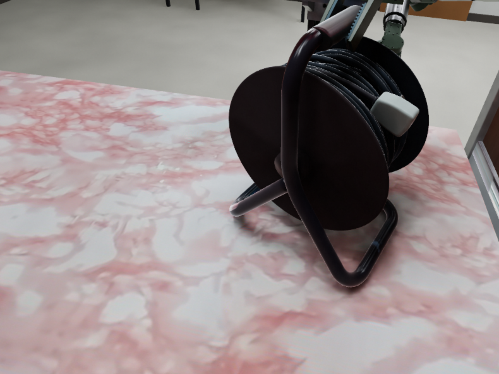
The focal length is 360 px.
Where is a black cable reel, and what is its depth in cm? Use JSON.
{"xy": [290, 138], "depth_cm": 36.8}
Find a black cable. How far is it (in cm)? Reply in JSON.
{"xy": [393, 116], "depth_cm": 39.0}
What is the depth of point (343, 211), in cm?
44.0
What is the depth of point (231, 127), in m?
0.48
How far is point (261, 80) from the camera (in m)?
0.41
